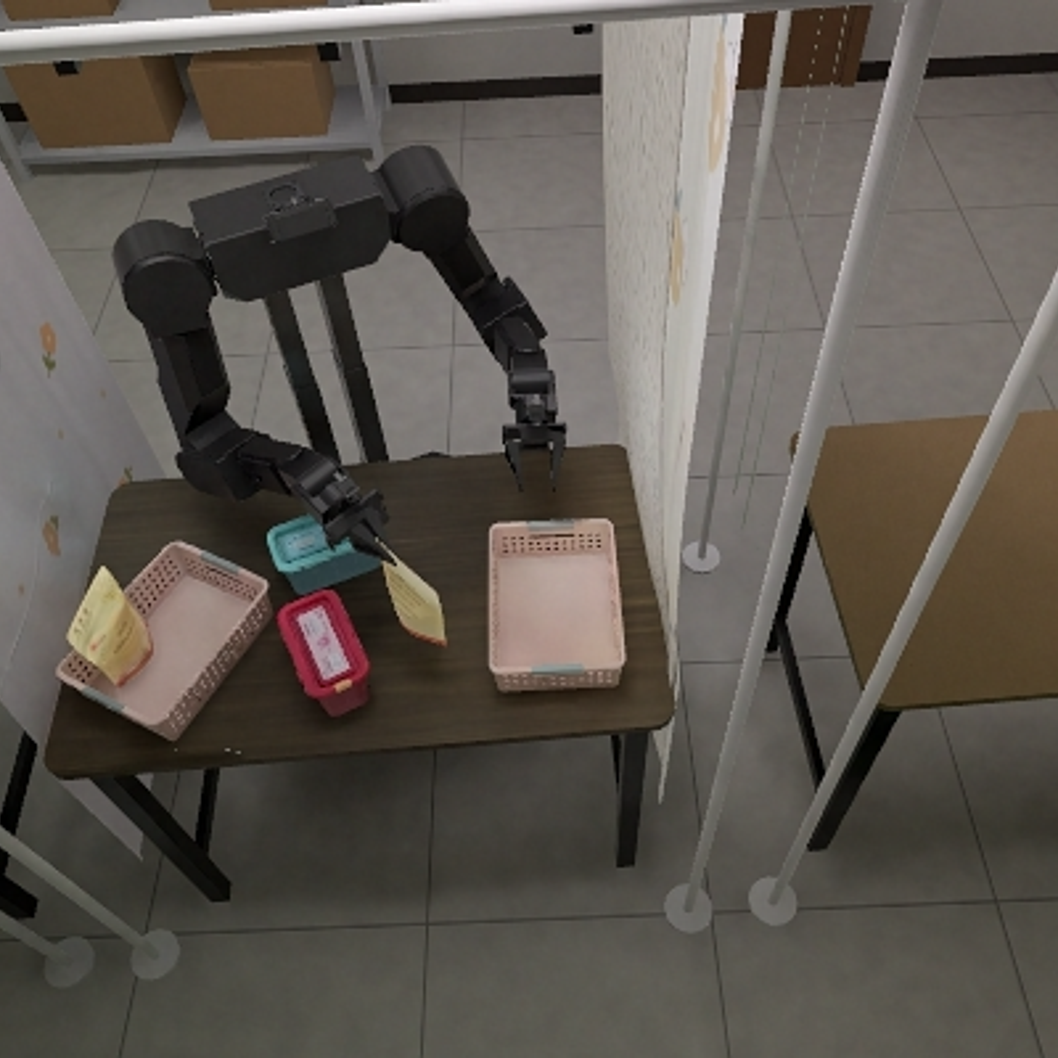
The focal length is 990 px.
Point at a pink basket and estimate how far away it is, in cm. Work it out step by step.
Location: (572, 591)
Endpoints: (489, 604), (620, 604)
Apparent size = 620 - 489 = 131 px
Real size ~ 21.9 cm
Distance from the camera = focal length * real size / apparent size = 990 * 21.9 / 131 = 165.5 cm
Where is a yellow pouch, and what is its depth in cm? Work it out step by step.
Location: (104, 644)
Endpoints: (83, 655), (132, 607)
Apparent size = sqrt((132 - 83)**2 + (655 - 607)**2) = 69 px
Real size ~ 11.3 cm
Distance from the camera = focal length * real size / apparent size = 990 * 11.3 / 69 = 162.1 cm
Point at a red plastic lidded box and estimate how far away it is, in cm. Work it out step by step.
Location: (337, 665)
Endpoints: (301, 597), (350, 708)
Apparent size = sqrt((350 - 301)**2 + (708 - 597)**2) = 121 px
Real size ~ 19.4 cm
Distance from the camera = focal length * real size / apparent size = 990 * 19.4 / 121 = 158.7 cm
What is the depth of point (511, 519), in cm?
180.4
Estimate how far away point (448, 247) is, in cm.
155.5
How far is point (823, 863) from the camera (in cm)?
214.0
